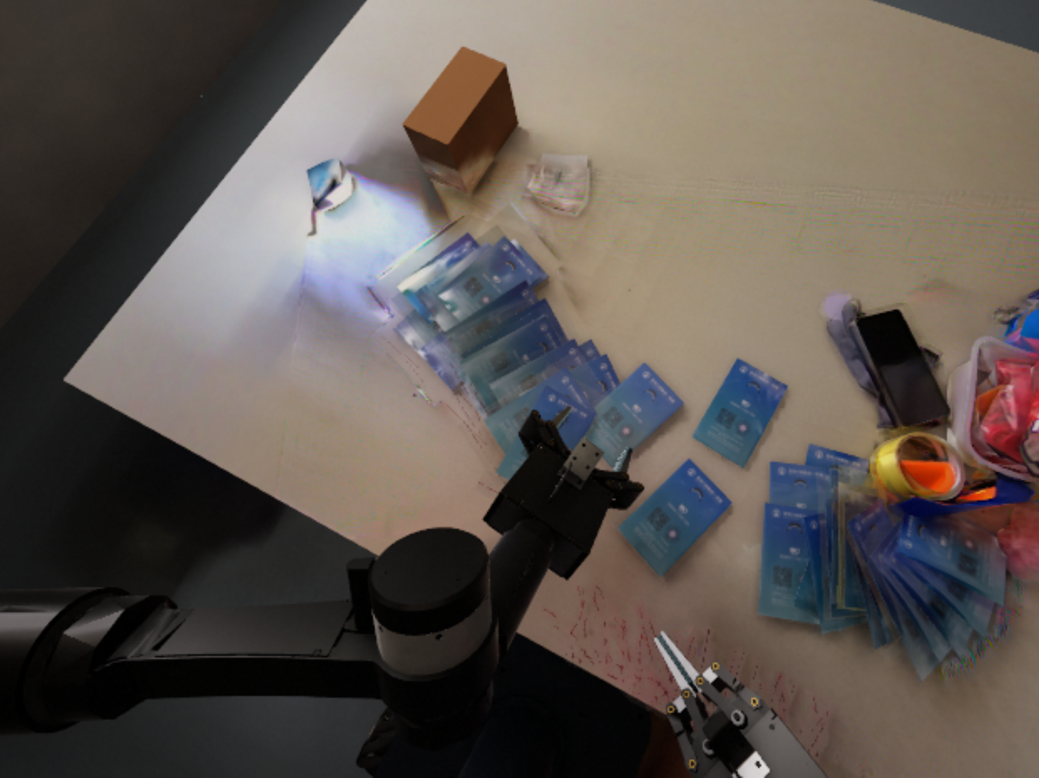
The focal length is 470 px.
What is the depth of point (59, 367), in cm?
147.7
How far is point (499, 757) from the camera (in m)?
0.771
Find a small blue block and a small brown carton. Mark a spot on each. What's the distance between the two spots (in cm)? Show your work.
Small blue block: pixel (330, 191), depth ~ 73.6 cm
Small brown carton: pixel (472, 81), depth ~ 67.6 cm
Offset across the image ~ 27.6 cm
Depth offset = 73.6 - 67.6 = 6.0 cm
Distance = sqrt(offset across the image**2 + depth offset**2) = sqrt(27.6**2 + 6.0**2) = 28.2 cm
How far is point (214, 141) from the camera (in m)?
1.701
